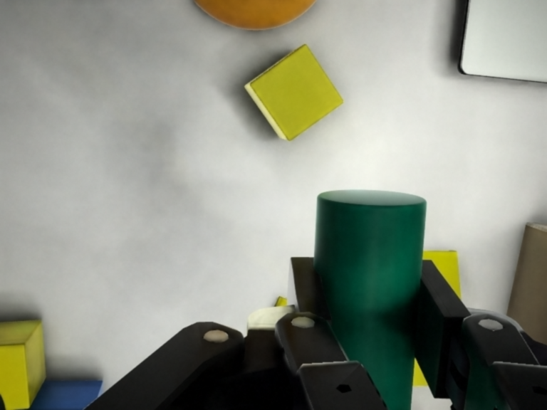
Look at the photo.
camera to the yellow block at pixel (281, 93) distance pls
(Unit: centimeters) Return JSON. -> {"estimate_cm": 25.1}
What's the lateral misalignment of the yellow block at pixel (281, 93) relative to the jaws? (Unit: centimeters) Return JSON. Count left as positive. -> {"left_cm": 1.8}
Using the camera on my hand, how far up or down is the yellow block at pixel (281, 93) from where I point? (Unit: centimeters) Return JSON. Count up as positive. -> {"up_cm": 4.5}
